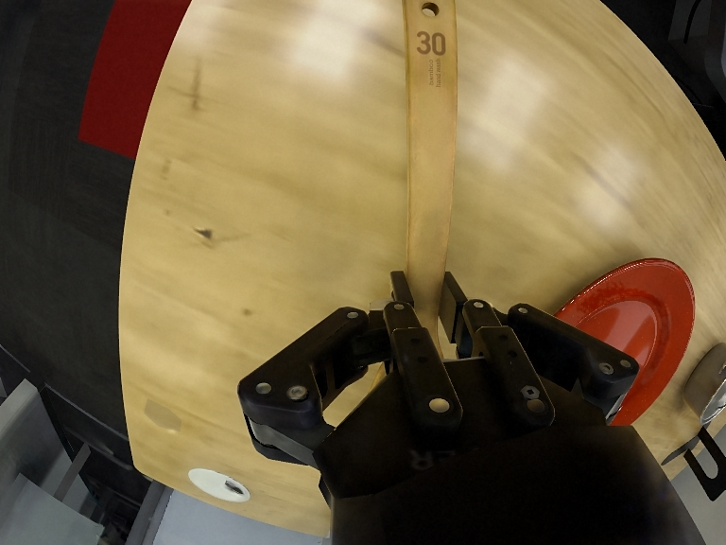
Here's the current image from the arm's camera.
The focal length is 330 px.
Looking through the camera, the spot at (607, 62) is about fifteen centimetres away.
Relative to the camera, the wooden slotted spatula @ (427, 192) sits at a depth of fourteen centimetres.
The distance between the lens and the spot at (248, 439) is thirty centimetres.
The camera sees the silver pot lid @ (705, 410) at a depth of twenty-four centimetres.
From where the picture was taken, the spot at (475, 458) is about four centimetres away.
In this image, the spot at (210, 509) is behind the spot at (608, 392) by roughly forty-four centimetres.
